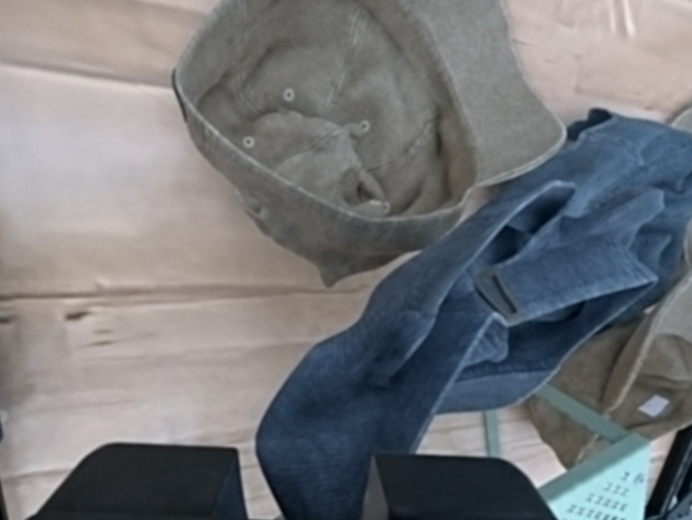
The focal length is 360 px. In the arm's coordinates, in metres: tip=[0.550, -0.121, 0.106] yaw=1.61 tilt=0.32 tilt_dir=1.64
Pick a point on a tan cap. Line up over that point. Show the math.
Tan cap: pixel (358, 172)
Going straight down, the gripper lands at: (248, 339)
Offset right in the image: about 0.066 m
Offset up in the image: about 0.134 m
Image right, in the arm's axes = (cos(yaw), sin(yaw)) = (cos(1.61), sin(1.61)) = (-0.039, 0.999)
Image up, in the arm's axes = (-sin(yaw), cos(yaw)) = (-0.999, -0.039)
Move = offset right * image right + offset up * image up = 0.066 * (-0.039, 0.999) + 0.134 * (-0.999, -0.039) = (-0.136, 0.061) m
Goal = tip + move = (0.550, -0.121) + (-0.136, 0.061) = (0.414, -0.060) m
Distance to move = sqrt((-0.136)^2 + 0.061^2) = 0.149 m
Lined up before the move (within 0.02 m)? 0.149 >= 0.02, so no
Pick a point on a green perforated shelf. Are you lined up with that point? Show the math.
Green perforated shelf: pixel (629, 446)
Going straight down, the gripper lands at: (248, 339)
Offset right in the image: about 0.241 m
Offset up in the image: about -0.040 m
Image right, in the arm's axes = (cos(yaw), sin(yaw)) = (cos(1.61), sin(1.61)) = (-0.039, 0.999)
Image up, in the arm's axes = (-sin(yaw), cos(yaw)) = (-0.999, -0.039)
Move = offset right * image right + offset up * image up = 0.241 * (-0.039, 0.999) + (-0.040) * (-0.999, -0.039) = (0.031, 0.242) m
Goal = tip + move = (0.550, -0.121) + (0.031, 0.242) = (0.581, 0.121) m
Distance to move = sqrt(0.031^2 + 0.242^2) = 0.244 m
Lined up (within 0.02 m)? 0.244 >= 0.02, so no
